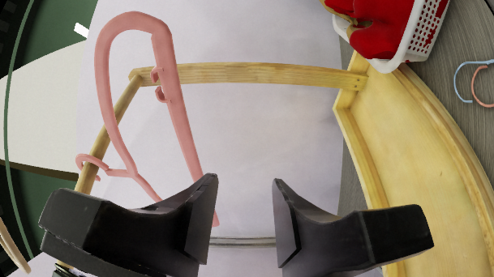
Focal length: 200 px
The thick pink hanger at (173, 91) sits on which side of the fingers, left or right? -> left
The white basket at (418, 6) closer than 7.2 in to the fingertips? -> no
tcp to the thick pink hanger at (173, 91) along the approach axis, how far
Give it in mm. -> 58 mm
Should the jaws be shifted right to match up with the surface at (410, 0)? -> yes
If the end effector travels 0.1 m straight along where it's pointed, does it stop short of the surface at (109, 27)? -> no
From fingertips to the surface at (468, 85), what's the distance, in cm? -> 32.6 cm
